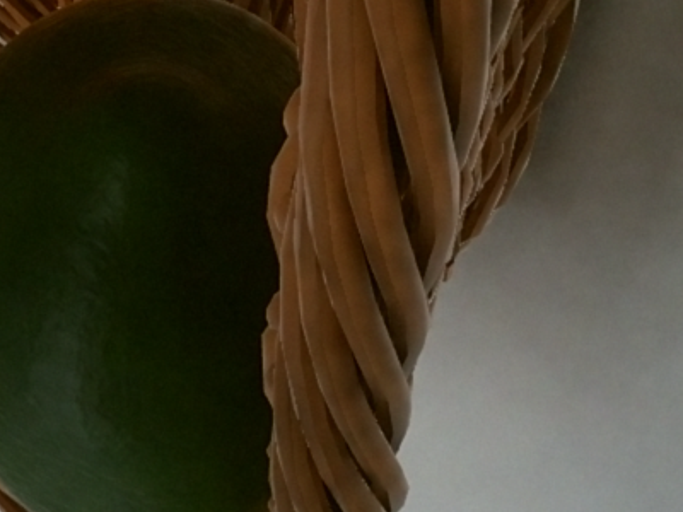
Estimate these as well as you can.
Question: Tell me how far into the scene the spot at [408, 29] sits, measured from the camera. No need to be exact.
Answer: about 8 centimetres

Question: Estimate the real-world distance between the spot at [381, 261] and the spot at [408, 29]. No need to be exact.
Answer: about 2 centimetres

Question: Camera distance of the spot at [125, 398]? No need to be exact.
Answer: about 16 centimetres

